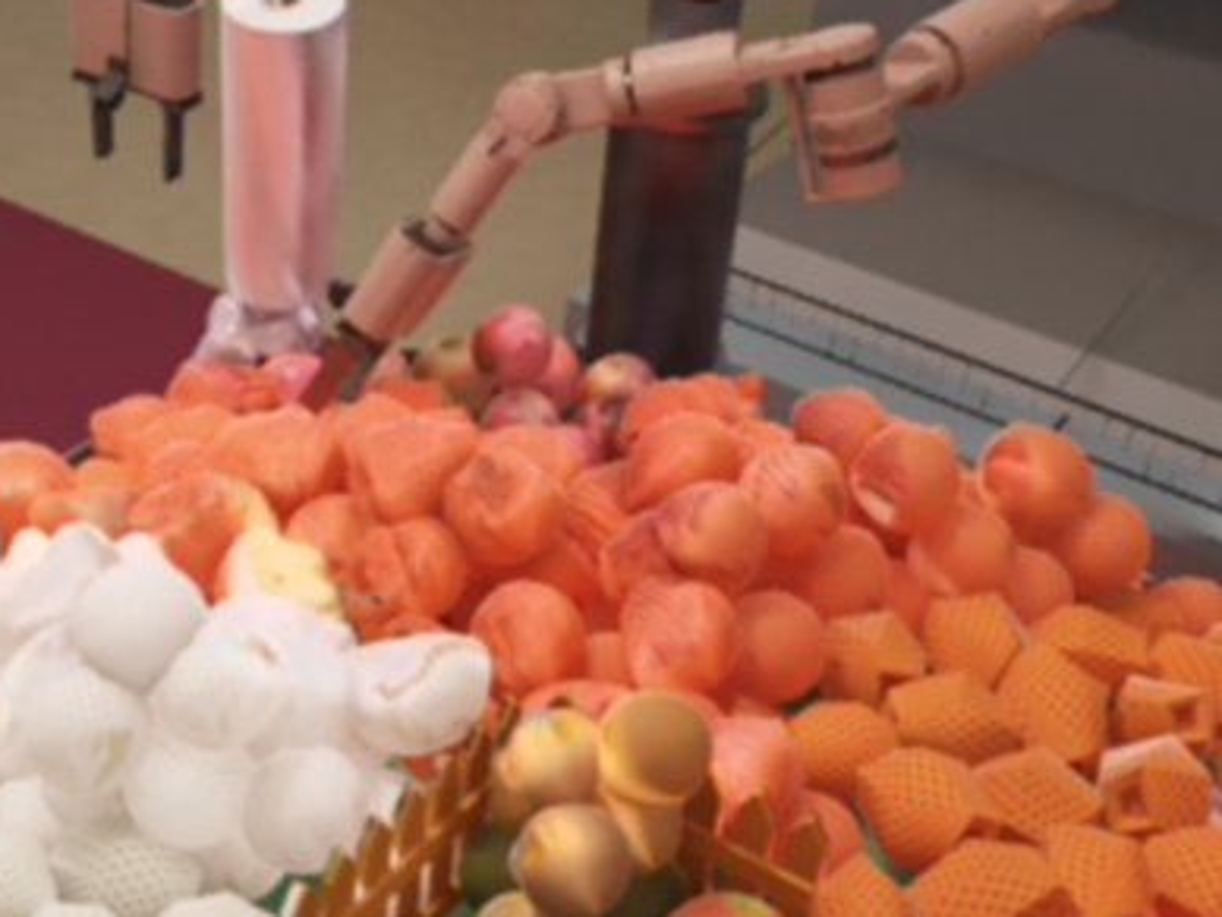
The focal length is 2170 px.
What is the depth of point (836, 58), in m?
1.862
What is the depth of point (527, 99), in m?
1.937
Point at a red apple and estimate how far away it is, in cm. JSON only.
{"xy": [508, 363], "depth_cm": 210.2}
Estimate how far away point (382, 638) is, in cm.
167.5
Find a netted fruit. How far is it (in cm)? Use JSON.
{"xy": [181, 515], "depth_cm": 171.6}
